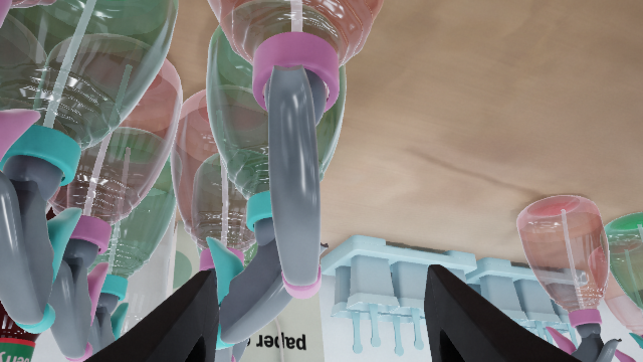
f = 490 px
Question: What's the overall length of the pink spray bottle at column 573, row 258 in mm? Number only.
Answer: 120

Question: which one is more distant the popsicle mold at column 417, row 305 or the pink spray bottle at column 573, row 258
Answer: popsicle mold

